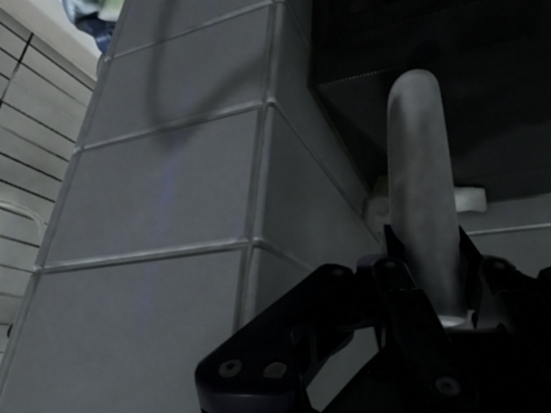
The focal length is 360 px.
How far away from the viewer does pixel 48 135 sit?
1335 millimetres

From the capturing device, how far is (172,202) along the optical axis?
19.2 centimetres

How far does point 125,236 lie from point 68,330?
4.9 centimetres

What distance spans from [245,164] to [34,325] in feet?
0.429

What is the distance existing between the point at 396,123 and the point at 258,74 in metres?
0.080

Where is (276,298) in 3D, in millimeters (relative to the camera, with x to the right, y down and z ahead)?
(5, 41, 159)

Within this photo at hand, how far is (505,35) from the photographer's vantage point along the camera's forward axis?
169 millimetres

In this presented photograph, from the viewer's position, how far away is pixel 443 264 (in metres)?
0.121

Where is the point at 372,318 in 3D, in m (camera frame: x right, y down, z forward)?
(0.036, 0.039, 0.116)

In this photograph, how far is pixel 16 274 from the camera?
118.4cm

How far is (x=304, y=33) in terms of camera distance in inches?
9.55

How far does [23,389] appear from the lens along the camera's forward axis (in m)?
0.189

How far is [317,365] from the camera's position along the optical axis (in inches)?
4.23

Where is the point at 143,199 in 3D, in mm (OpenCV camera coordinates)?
(-60, -2, 204)

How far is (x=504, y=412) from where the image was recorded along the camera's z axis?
0.197 feet

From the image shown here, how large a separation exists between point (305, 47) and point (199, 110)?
8.5 cm
